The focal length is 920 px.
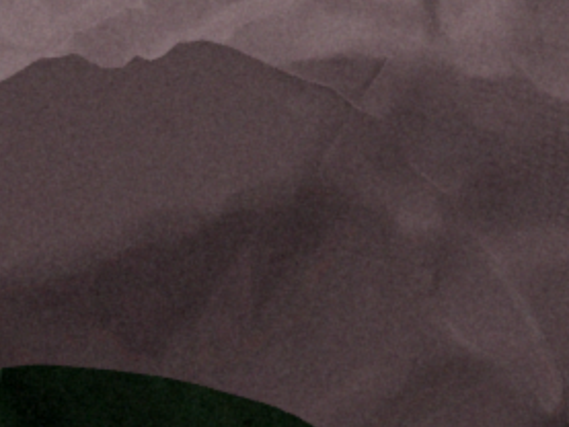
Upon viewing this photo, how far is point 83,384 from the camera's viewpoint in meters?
0.072

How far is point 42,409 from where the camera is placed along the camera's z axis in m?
0.077

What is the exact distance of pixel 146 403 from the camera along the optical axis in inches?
2.69

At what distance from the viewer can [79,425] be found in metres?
0.075

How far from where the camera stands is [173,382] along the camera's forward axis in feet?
0.219

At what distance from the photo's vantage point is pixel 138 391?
68 millimetres
